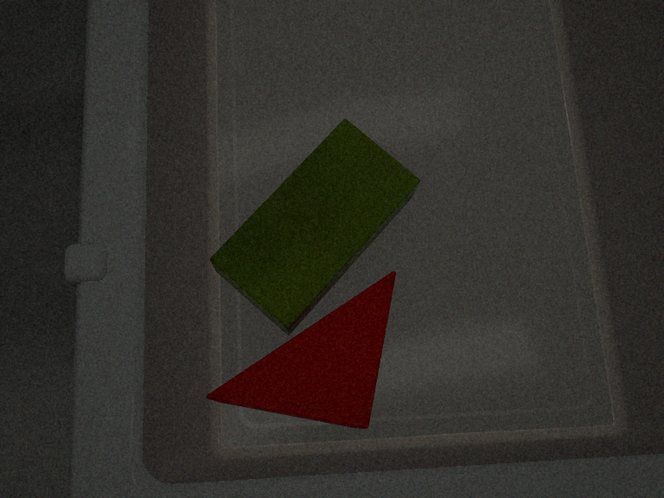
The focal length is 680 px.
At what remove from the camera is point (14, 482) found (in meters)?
0.163

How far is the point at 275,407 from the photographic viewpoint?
0.469ft

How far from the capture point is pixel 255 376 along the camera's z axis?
0.144 metres

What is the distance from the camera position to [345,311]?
0.488 ft

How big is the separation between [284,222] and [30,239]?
68 millimetres

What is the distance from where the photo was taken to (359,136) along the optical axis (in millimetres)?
173

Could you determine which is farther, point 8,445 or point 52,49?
point 52,49

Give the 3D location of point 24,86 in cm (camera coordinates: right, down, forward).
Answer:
(-8.6, -4.5, 18.9)

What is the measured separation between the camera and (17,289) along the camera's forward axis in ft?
0.573

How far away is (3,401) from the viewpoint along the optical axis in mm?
168

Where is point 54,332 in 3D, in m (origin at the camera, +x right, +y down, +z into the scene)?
(-0.070, 0.021, 0.172)

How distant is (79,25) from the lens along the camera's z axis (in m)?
0.194

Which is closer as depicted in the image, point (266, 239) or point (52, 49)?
point (266, 239)

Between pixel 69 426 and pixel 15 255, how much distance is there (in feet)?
0.153

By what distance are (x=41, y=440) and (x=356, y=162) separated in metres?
0.103
